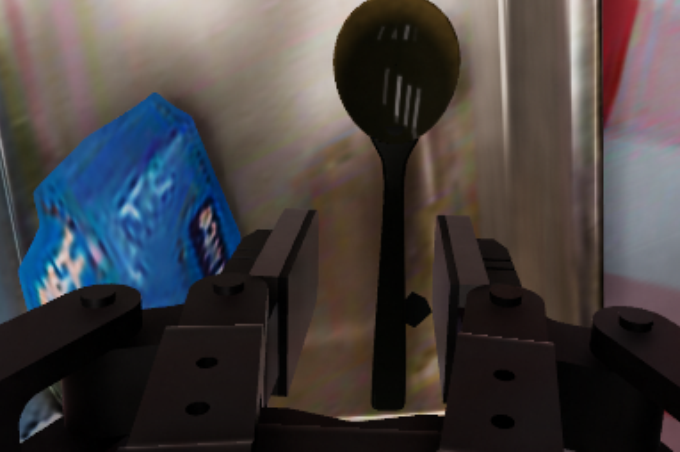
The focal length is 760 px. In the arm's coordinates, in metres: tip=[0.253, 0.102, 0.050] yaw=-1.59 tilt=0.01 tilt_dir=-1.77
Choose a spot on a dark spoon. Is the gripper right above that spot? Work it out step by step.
Dark spoon: pixel (415, 54)
Going straight down, the gripper lands at: (381, 170)
Error right in the picture ≈ 0.008 m
Error up in the picture ≈ 0.036 m
Picture right, in the arm's axes = (cos(yaw), sin(yaw)) = (cos(-1.59), sin(-1.59)) = (-0.019, -1.000)
Picture up, in the arm's axes = (-sin(yaw), cos(yaw)) = (1.000, -0.019)
Move = error right · picture right + error up · picture up = 0.008 · (-0.019, -1.000) + 0.036 · (1.000, -0.019) = (0.036, -0.009) m
Goal = tip + move = (0.253, 0.102) + (0.036, -0.009) = (0.289, 0.093) m
Length of the move = √(0.036² + (-0.009)²) = 0.037 m
Lined up (within 0.02 m)? 0.037 ≥ 0.02, so no
